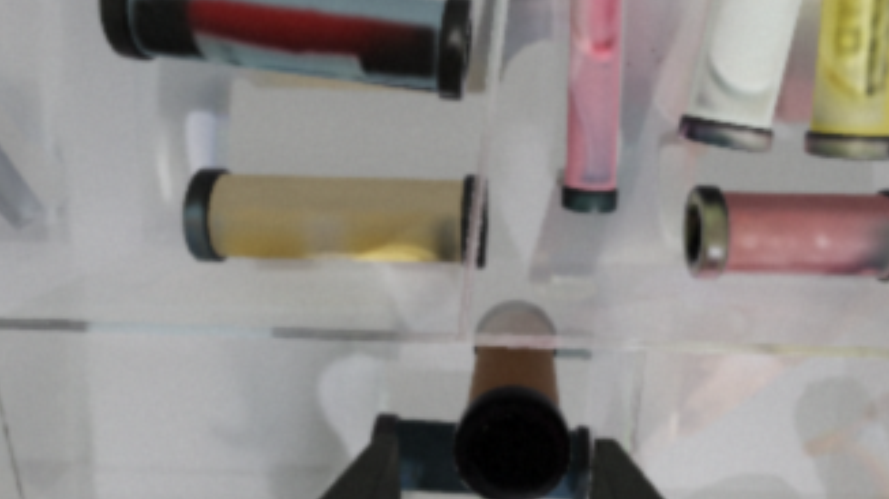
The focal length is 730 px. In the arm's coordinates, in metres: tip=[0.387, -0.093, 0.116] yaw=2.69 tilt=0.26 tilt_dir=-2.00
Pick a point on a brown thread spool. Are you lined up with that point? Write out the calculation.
Brown thread spool: at (522, 456)
Spot straight below the gripper: (498, 394)
Error right in the image ≈ 0.004 m
Error up in the image ≈ -0.007 m
Image right, in the arm's axes = (cos(yaw), sin(yaw)) = (cos(2.69), sin(2.69)) = (-0.900, 0.436)
Image up, in the arm's axes = (-sin(yaw), cos(yaw)) = (-0.436, -0.900)
Move = error right × image right + error up × image up = 0.004 × (-0.900, 0.436) + (-0.007) × (-0.436, -0.900) = (-0.001, 0.008) m
Goal = tip + move = (0.387, -0.093) + (-0.001, 0.008) = (0.386, -0.085) m
Distance to move = √((-0.001)² + 0.008²) = 0.008 m
Lined up (within 0.02 m)? 0.008 < 0.02, so yes
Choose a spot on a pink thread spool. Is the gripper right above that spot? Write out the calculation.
Pink thread spool: at (814, 219)
Spot straight below the gripper: (498, 394)
Error right in the image ≈ 0.061 m
Error up in the image ≈ 0.030 m
Image right, in the arm's axes = (cos(yaw), sin(yaw)) = (cos(2.69), sin(2.69)) = (-0.900, 0.436)
Image up, in the arm's axes = (-sin(yaw), cos(yaw)) = (-0.436, -0.900)
Move = error right × image right + error up × image up = 0.061 × (-0.900, 0.436) + 0.030 × (-0.436, -0.900) = (-0.068, 0.000) m
Goal = tip + move = (0.387, -0.093) + (-0.068, 0.000) = (0.319, -0.093) m
Distance to move = √((-0.068)² + 0.000²) = 0.068 m
Lined up (within 0.02 m)? 0.068 ≥ 0.02, so no
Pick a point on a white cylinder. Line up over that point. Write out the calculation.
White cylinder: at (754, 25)
Spot straight below the gripper: (498, 394)
Error right in the image ≈ 0.047 m
Error up in the image ≈ 0.066 m
Image right, in the arm's axes = (cos(yaw), sin(yaw)) = (cos(2.69), sin(2.69)) = (-0.900, 0.436)
Image up, in the arm's axes = (-sin(yaw), cos(yaw)) = (-0.436, -0.900)
Move = error right × image right + error up × image up = 0.047 × (-0.900, 0.436) + 0.066 × (-0.436, -0.900) = (-0.071, -0.039) m
Goal = tip + move = (0.387, -0.093) + (-0.071, -0.039) = (0.316, -0.132) m
Distance to move = √((-0.071)² + (-0.039)²) = 0.081 m
Already lined up (within 0.02 m)? 0.081 ≥ 0.02, so no
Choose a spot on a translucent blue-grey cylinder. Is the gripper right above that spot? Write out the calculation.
Translucent blue-grey cylinder: at (415, 47)
Spot straight below the gripper: (498, 394)
Error right in the image ≈ -0.016 m
Error up in the image ≈ 0.061 m
Image right, in the arm's axes = (cos(yaw), sin(yaw)) = (cos(2.69), sin(2.69)) = (-0.900, 0.436)
Image up, in the arm's axes = (-sin(yaw), cos(yaw)) = (-0.436, -0.900)
Move = error right × image right + error up × image up = -0.016 × (-0.900, 0.436) + 0.061 × (-0.436, -0.900) = (-0.012, -0.062) m
Goal = tip + move = (0.387, -0.093) + (-0.012, -0.062) = (0.375, -0.155) m
Distance to move = √((-0.012)² + (-0.062)²) = 0.063 m
Lined up (within 0.02 m)? 0.063 ≥ 0.02, so no
